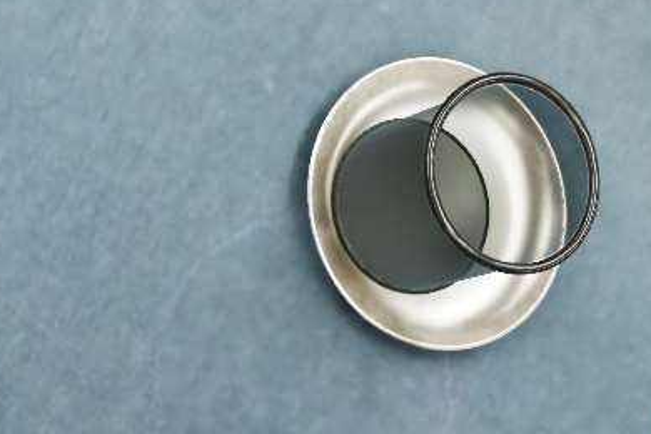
0.61 ft of clearance, enough for the dark cylindrical container?
Answer: yes
